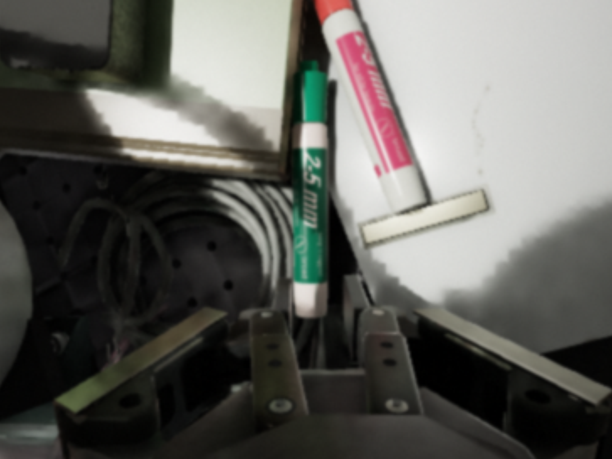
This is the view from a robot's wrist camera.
Question: The green marker located at (306, 294) vs the dark grey cable coil located at (155, 186): is the first one nearer the camera? Yes or no?
Answer: yes

Question: distance camera pixel (405, 44)
Answer: Pixel (405, 44) lies at roughly 21.9cm from the camera.

Question: Estimate depth: pixel (230, 353).
Answer: The distance from the camera to pixel (230, 353) is 14.8cm.

Question: Give the depth of pixel (120, 378) relative to the camera.
Answer: In this image, the depth of pixel (120, 378) is roughly 11.7cm.

